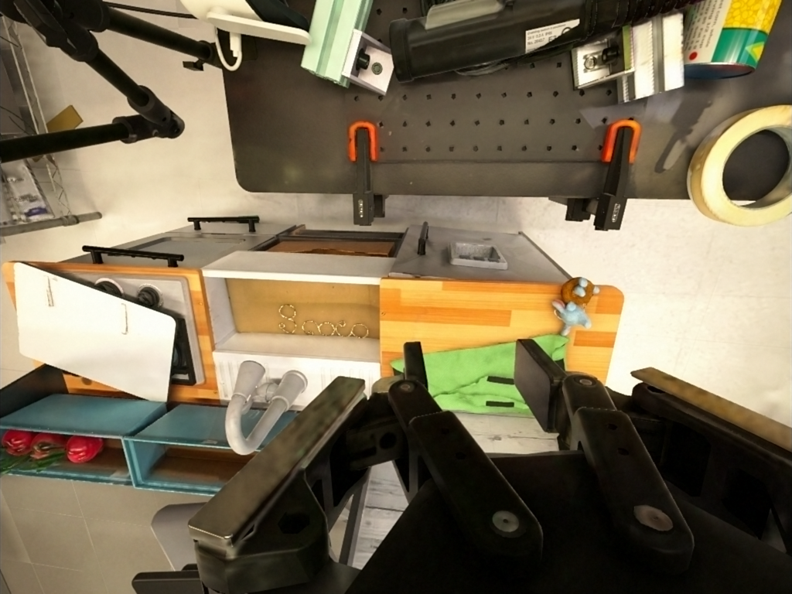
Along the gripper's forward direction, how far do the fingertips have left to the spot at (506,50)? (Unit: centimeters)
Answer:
About 22.9 centimetres along the axis.
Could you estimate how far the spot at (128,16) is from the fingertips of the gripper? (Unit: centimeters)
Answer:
That's about 36.3 centimetres.
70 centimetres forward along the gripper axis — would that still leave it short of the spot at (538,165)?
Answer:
No.
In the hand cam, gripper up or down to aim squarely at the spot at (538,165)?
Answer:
Nudge it up.
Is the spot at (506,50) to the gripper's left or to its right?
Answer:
That's right.
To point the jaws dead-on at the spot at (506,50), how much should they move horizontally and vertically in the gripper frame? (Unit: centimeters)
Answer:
The gripper should go 6.8 centimetres to the right and 18.6 centimetres up.
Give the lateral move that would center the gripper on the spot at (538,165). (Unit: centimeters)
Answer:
That's 12.8 centimetres to the right.
